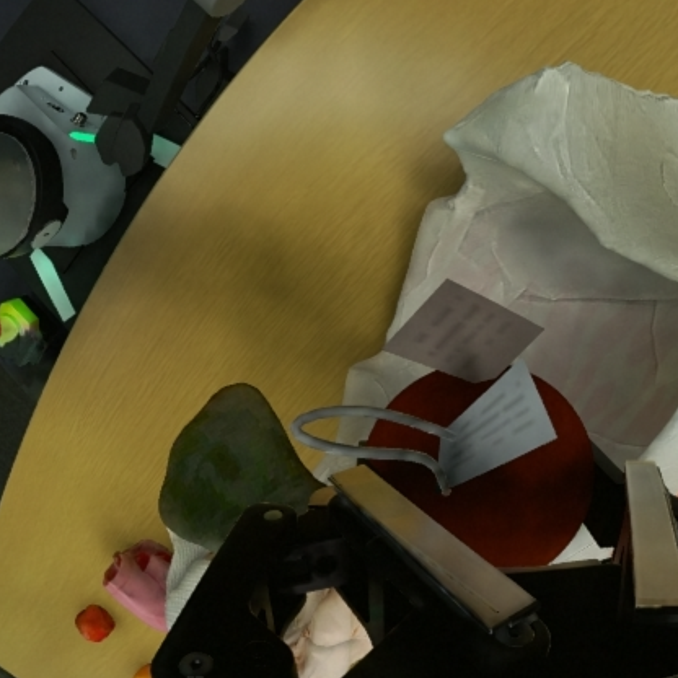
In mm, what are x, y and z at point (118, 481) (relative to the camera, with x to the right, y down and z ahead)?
(-228, 140, 462)

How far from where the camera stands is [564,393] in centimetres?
39.5

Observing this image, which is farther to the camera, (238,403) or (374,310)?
(374,310)

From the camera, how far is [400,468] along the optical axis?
12.8cm

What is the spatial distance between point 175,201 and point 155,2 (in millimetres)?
278

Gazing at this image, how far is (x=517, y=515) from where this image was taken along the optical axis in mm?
114

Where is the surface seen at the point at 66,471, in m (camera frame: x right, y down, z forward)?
(-0.293, 0.133, 0.465)

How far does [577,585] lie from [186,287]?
374 millimetres

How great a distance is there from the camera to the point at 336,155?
14.23 inches

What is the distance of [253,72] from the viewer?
1.135 feet

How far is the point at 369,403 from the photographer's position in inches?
13.17

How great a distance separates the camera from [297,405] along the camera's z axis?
0.423m

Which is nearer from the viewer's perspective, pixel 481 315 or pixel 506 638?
pixel 506 638

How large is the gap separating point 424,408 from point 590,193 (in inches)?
6.42

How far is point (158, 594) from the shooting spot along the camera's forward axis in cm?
43.3

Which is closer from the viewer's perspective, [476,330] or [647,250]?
[476,330]

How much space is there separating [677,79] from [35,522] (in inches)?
31.34

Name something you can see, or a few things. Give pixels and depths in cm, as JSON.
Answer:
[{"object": "red ball", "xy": [523, 457], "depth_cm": 11.6}, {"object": "pink cloth", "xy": [150, 561], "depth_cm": 45.5}]
